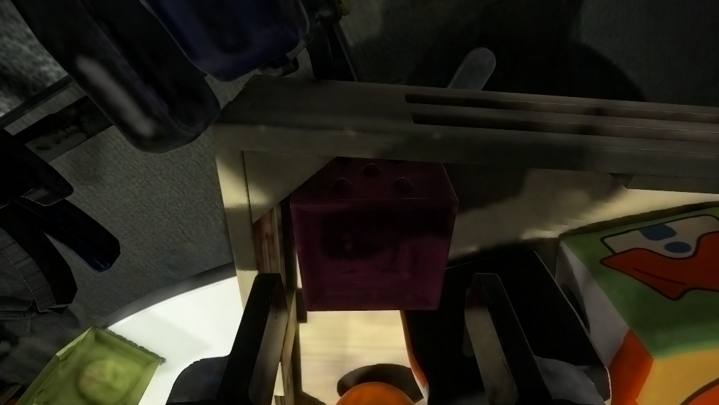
| depth difference (the surface at [132, 393] farther than the surface at [57, 39]) (inches) | 7 |
| the surface at [463, 351] vs the surface at [360, 352] nearer camera | surface at [463, 351] |
| camera-to-surface at [199, 277] distance (inches) | 9 |
| more remote of the surface at [44, 306] and the surface at [435, 29] | surface at [435, 29] |
